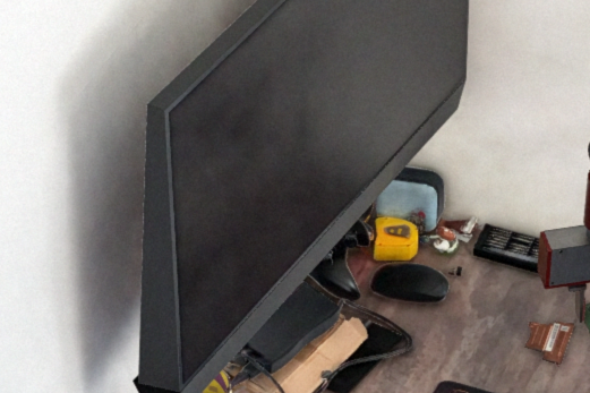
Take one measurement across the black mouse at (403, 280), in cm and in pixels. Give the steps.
True span: about 11.5 cm
Edges: (371, 277), (449, 286)
Apparent span = sqrt((449 - 371)^2 + (286 - 277)^2) = 79 px
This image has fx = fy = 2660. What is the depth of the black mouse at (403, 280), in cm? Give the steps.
Distance = focal length * true span / apparent span = 2660 * 11.5 / 79 = 387.2 cm
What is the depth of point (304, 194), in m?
3.439
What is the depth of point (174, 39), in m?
3.358
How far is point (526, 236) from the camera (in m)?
3.967
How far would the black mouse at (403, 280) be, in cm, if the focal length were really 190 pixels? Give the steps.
Distance = focal length * true span / apparent span = 190 * 11.5 / 79 = 27.7 cm
